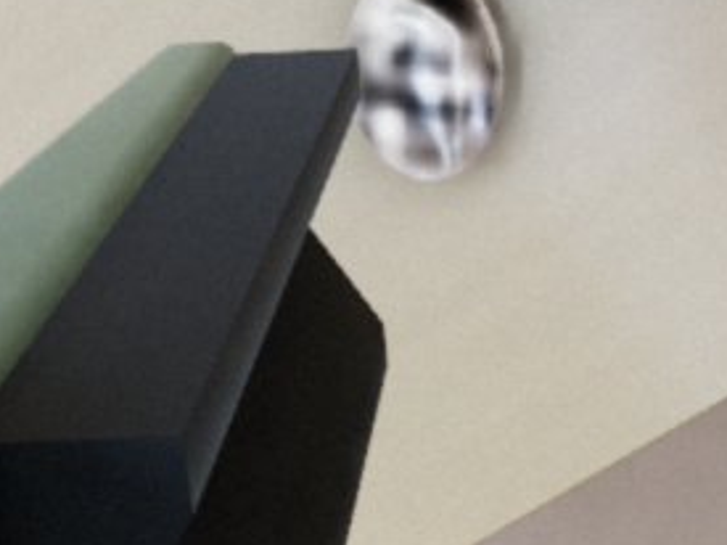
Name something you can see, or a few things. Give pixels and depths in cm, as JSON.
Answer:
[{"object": "silver spoon", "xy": [419, 43], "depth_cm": 29.0}]

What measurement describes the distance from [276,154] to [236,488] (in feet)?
0.054

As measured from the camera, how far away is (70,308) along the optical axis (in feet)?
0.222

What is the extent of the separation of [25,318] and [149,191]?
0.61 inches

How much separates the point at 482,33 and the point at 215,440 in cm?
23.0

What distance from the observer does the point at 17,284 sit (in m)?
0.068

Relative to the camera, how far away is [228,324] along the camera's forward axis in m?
0.065

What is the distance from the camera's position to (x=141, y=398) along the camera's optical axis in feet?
0.195

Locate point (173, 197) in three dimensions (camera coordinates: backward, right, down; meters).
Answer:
(-0.079, -0.009, -0.004)

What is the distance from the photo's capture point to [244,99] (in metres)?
0.093

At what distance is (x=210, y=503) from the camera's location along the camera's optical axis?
7.6 cm

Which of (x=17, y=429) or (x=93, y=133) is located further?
(x=93, y=133)

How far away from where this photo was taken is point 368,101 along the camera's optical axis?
0.292 m

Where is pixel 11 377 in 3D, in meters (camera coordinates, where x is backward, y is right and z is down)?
(-0.062, -0.013, 0.004)

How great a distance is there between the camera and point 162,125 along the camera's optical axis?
3.46 inches

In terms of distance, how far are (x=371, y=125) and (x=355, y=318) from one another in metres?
0.191

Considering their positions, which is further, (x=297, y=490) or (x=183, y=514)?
(x=297, y=490)
